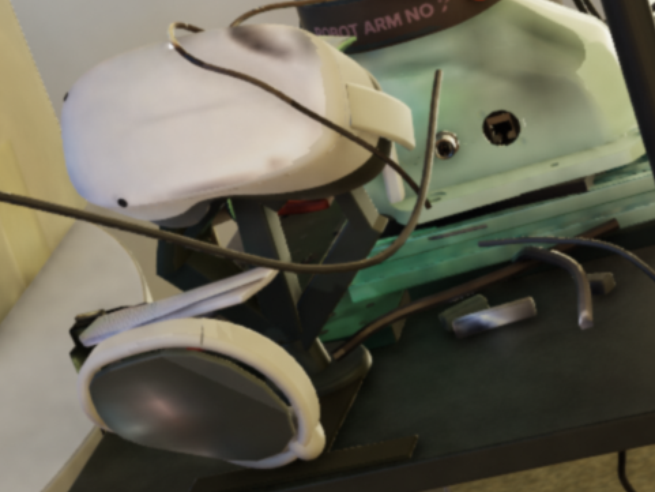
Question: what is distance of pixel x=569, y=382 to the camera
1. 2.26m
2. 1.36m
Answer: 2. 1.36m

Question: Give the 3D distance separating pixel x=544, y=458 and pixel x=569, y=382.
1. 0.11m
2. 0.33m
3. 0.19m
4. 0.06m
Answer: 4. 0.06m

Question: What's the depth to pixel x=586, y=90?
1. 1.51m
2. 2.61m
Answer: 1. 1.51m

Question: What depth does the camera see pixel x=357, y=98 at?
1. 13.18m
2. 1.34m
3. 6.16m
4. 2.88m
Answer: 2. 1.34m

Question: Need depth of pixel x=346, y=106 from the camera.
1. 2.76m
2. 0.64m
3. 5.72m
4. 1.33m
Answer: 4. 1.33m

